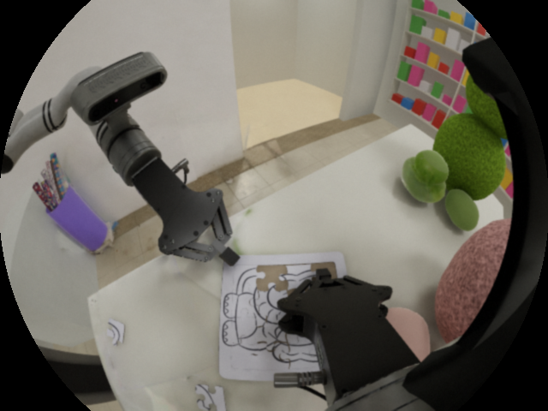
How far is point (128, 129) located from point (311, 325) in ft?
0.83

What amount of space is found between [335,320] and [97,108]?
0.763 ft

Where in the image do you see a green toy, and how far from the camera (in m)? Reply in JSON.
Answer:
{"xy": [462, 159], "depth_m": 0.190}

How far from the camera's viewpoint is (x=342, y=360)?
0.06 metres

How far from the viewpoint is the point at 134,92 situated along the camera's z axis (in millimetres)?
116

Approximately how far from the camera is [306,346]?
0.471ft

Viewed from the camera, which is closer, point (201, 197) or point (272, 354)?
point (272, 354)

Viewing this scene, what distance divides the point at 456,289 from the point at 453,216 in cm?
18.6

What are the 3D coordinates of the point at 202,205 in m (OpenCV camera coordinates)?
(-0.073, 0.000, 0.185)

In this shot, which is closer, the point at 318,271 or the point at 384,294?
the point at 384,294

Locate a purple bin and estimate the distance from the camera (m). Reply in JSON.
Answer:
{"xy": [72, 217], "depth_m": 0.781}

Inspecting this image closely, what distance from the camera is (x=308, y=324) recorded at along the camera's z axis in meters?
0.10

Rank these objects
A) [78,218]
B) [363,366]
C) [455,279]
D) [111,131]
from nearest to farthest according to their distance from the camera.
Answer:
[363,366]
[455,279]
[111,131]
[78,218]

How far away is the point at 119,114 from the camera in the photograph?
13.4cm

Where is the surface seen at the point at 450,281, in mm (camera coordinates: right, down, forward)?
(163, 70, 110)

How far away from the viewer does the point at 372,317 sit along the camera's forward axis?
90 mm

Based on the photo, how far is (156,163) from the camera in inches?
6.93

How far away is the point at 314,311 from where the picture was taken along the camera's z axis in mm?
107

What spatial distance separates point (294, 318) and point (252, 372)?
0.252ft
